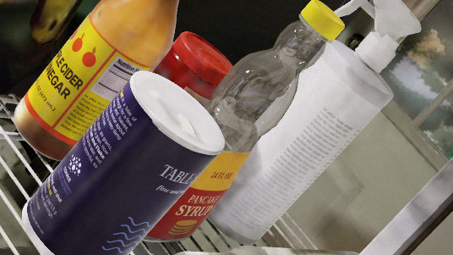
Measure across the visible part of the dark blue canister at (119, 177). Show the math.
Real size ≈ 8.2 cm
Edges: (78, 140), (163, 216)
Apparent size = √((163 − 78)² + (216 − 140)²) = 114 px
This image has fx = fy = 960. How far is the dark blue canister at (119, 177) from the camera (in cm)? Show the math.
Distance from the camera = focal length × real size ÷ apparent size = 960 × 8.2 ÷ 114 = 69.1 cm
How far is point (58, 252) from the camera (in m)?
0.69
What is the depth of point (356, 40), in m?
2.35
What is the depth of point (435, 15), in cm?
226.2
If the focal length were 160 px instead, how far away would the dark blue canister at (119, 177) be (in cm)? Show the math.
Distance from the camera = focal length × real size ÷ apparent size = 160 × 8.2 ÷ 114 = 11.5 cm
